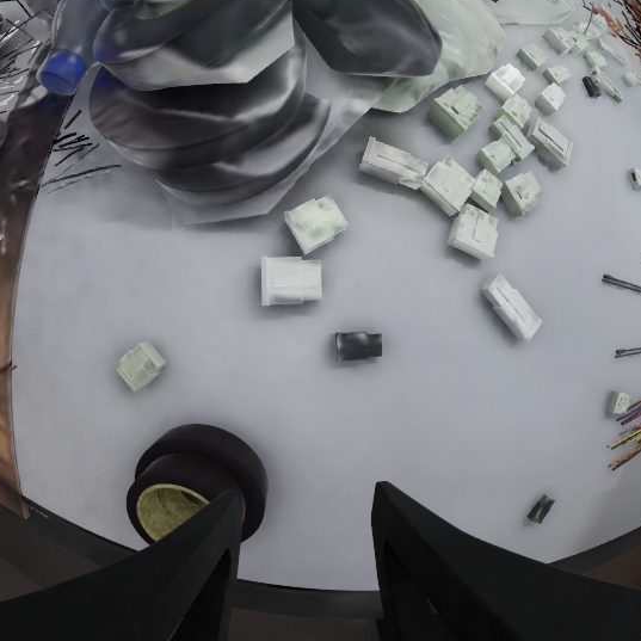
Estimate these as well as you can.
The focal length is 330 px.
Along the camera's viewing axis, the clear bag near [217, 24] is 0.067 m out.
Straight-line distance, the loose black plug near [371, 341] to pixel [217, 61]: 0.122 m.
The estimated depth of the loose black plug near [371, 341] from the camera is 0.138 m.
